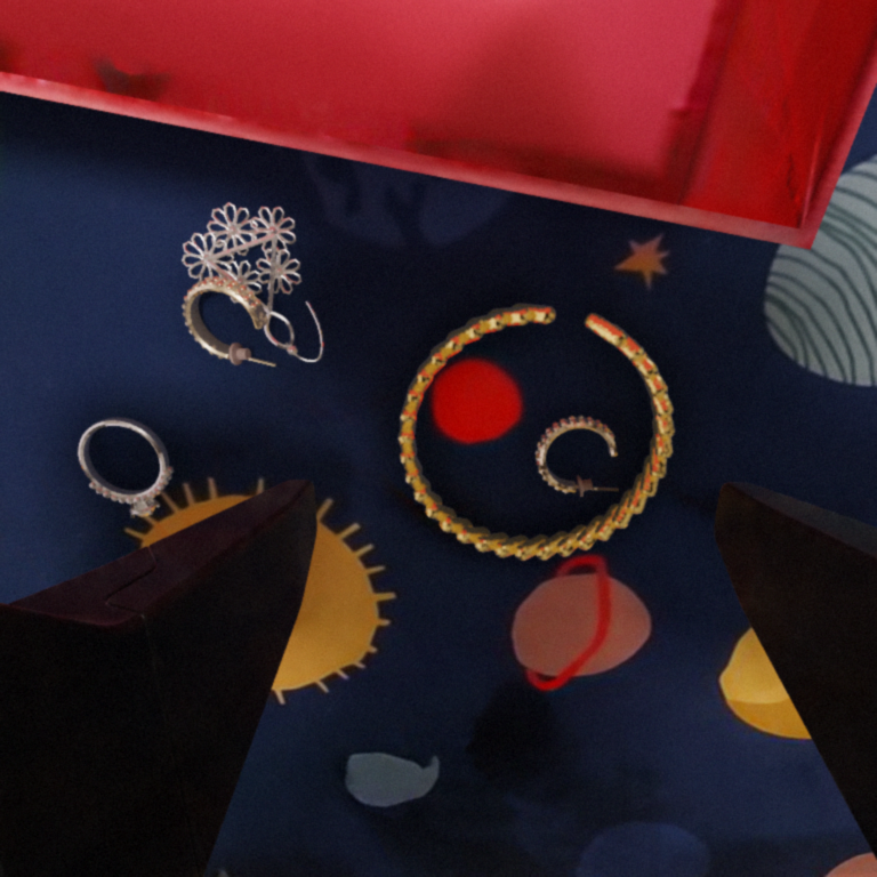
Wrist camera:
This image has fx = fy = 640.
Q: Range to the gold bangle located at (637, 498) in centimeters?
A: 14.1
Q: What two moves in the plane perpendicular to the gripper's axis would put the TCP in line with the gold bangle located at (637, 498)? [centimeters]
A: 3.0 to the right, 1.1 down
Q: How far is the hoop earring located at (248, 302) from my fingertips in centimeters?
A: 6.5
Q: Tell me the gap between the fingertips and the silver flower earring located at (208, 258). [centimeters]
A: 7.8
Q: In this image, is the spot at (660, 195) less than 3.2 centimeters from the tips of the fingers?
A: no
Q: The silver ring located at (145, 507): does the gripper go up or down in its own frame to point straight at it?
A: down
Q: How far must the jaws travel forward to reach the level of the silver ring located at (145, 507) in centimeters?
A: 3.2
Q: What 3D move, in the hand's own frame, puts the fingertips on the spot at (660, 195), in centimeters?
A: 2.8 to the right, 5.1 up, 3.1 forward
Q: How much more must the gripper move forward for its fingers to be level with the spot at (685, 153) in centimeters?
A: 3.0
